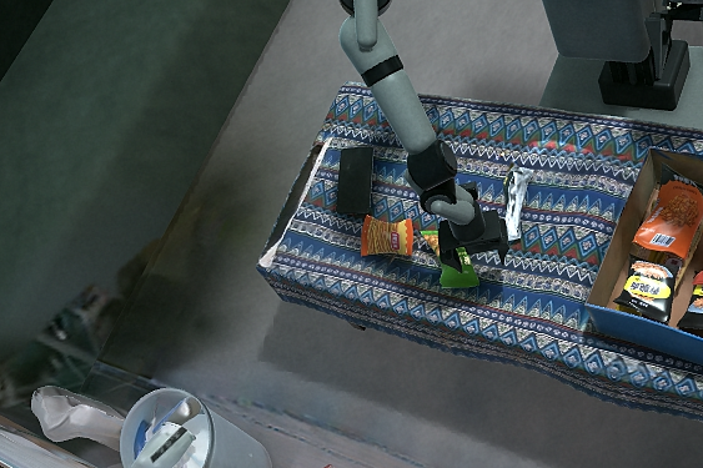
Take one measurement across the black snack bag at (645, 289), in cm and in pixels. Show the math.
Actual size ≈ 8.7 cm
Edges: (640, 312), (653, 262)
Apparent size = √((653 - 640)² + (312 - 262)²) = 52 px
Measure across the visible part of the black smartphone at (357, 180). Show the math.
Actual size ≈ 7.4 cm
Edges: (338, 179), (371, 181)
Apparent size = √((371 - 338)² + (181 - 179)²) = 33 px
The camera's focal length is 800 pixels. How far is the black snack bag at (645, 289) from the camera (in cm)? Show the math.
Depth = focal length × actual size / apparent size = 800 × 8.7 / 52 = 133.8 cm
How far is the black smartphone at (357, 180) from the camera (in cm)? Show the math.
Depth = focal length × actual size / apparent size = 800 × 7.4 / 33 = 179.4 cm
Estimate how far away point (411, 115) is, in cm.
120.0
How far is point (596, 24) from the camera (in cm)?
137.9
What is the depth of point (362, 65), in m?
1.19
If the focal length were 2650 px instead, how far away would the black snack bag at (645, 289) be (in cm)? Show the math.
Depth = focal length × actual size / apparent size = 2650 × 8.7 / 52 = 443.4 cm
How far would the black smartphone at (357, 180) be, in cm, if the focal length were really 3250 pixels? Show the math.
Depth = focal length × actual size / apparent size = 3250 × 7.4 / 33 = 728.8 cm
